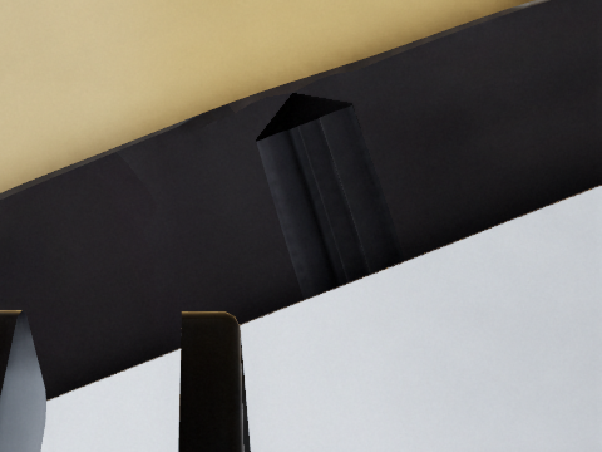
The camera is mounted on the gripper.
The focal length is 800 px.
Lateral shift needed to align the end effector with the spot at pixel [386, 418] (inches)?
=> 1.7 in right
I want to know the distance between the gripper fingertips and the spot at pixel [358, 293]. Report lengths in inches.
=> 2.0 in
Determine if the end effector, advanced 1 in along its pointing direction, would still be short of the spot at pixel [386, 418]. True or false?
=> false
